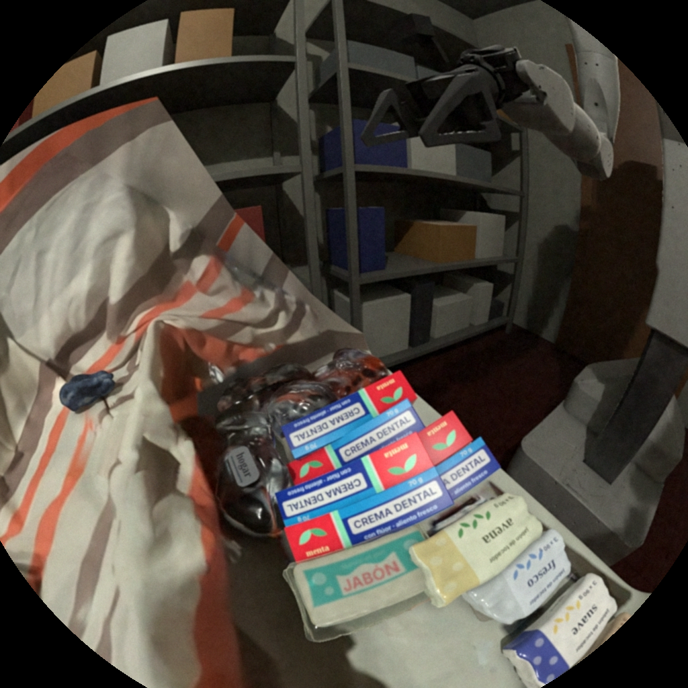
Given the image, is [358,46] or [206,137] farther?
[206,137]

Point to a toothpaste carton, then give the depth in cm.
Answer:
(306, 543), 18.8 cm

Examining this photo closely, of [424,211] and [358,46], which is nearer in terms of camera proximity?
[358,46]

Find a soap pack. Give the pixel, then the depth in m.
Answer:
(495, 535), 0.144 m

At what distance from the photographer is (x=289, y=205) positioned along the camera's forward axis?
1132mm

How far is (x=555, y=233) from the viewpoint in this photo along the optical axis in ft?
4.166

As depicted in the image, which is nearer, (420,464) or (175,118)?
(420,464)

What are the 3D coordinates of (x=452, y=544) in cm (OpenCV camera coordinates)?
(7.6, 14.1, 14.5)

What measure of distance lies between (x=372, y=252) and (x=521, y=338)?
127.6 cm

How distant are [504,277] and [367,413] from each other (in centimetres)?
199.1

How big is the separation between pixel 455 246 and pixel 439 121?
1175 millimetres

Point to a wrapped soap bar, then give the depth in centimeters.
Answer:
[381,586], 13.5 centimeters

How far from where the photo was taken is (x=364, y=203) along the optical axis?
128.2 centimetres

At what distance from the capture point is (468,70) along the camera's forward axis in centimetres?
13.5

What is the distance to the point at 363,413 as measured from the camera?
0.890 ft

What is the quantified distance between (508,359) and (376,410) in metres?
1.445

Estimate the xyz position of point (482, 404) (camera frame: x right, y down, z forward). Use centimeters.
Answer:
(61.8, 27.2, 109.6)

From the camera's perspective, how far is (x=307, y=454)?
25.3 centimetres

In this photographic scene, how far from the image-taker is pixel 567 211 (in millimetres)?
1137

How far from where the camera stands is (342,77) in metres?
0.603
